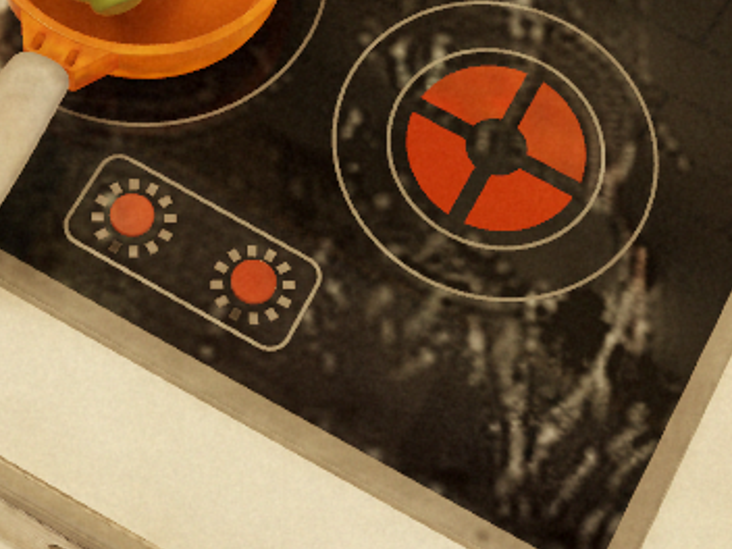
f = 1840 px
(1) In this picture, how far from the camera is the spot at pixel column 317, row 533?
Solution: ~18.1 in
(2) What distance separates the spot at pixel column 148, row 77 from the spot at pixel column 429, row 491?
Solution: ~5.3 in
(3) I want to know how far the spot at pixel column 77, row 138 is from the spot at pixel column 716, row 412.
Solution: ~7.2 in
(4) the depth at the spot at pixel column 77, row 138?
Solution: ~19.1 in
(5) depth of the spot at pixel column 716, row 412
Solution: ~19.1 in
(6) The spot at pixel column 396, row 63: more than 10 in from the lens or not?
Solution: yes
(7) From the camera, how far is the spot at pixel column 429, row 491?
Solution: ~18.2 in
